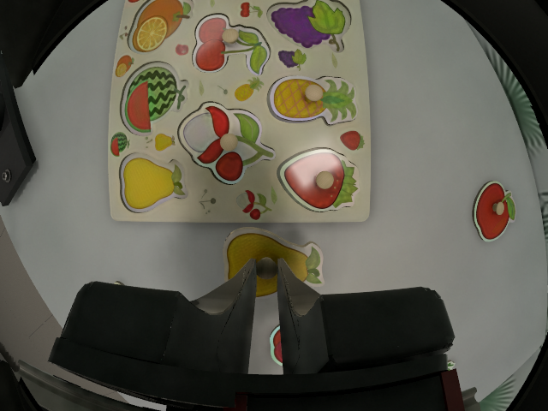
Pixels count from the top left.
(1) how far away is the fruit puzzle board at (152, 139) from the surface at (270, 360)
Solution: The fruit puzzle board at (152, 139) lies at a distance from the surface at (270, 360) of about 23.0 cm.
(2) How far does the fruit puzzle board at (152, 139) lie from the point of view of this shot?
Solution: Along the camera's viewing axis, the fruit puzzle board at (152, 139) is 19.4 cm out.
(3) What is the true 3D distance from the surface at (329, 80) to the surface at (215, 244)?
Solution: Straight-line distance, the surface at (329, 80) to the surface at (215, 244): 16.0 cm.
